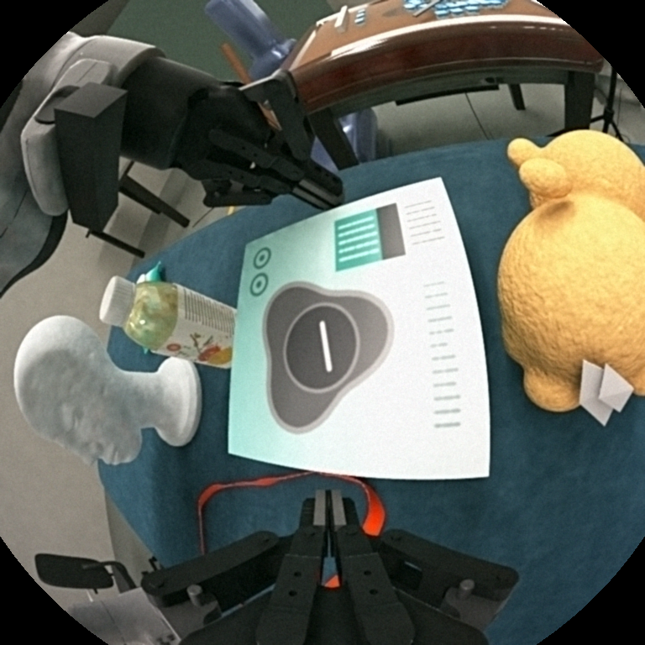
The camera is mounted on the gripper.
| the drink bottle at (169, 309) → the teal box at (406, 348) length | 7.4 inches. |
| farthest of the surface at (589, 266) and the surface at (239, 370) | The surface at (239, 370). |
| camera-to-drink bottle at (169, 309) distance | 7.8 inches. |
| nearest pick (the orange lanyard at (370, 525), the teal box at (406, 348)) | The teal box. |
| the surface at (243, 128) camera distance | 5.0 inches. |
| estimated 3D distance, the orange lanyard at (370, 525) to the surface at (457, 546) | 3.1 inches. |
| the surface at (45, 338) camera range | 7.0 inches. |
